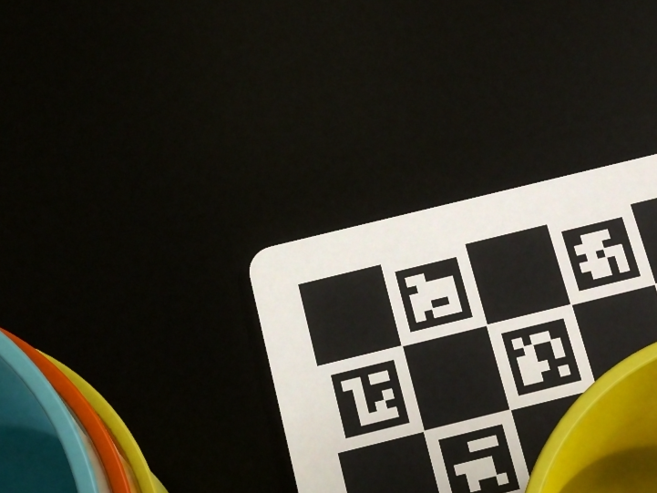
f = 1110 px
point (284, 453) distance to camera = 25.3 cm
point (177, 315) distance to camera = 26.3 cm
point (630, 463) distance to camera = 23.8 cm
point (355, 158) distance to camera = 27.2 cm
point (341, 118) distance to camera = 27.5 cm
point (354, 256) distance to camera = 25.8 cm
